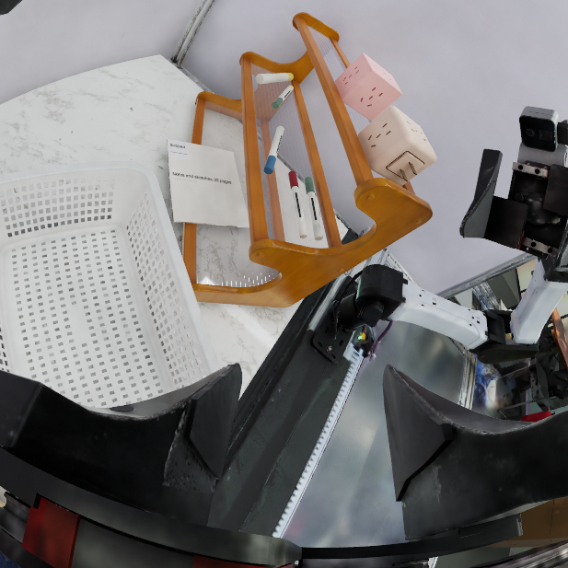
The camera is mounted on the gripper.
Input: Where along the depth axis is the pink socket cube near (375, 87), counting from the camera?
Output: 32.7cm
Input: At what distance from the camera does the white notebook near (202, 172) appear?
Output: 52.2cm
Input: camera to the brown wooden rack near (226, 272) longer than camera to the beige socket cube near (382, 147)? Answer yes or no.
Output: Yes
Input: Which sits in front relative to the camera, the white plastic basket near (131, 174) or pixel (213, 307)?
Output: The white plastic basket near (131, 174)
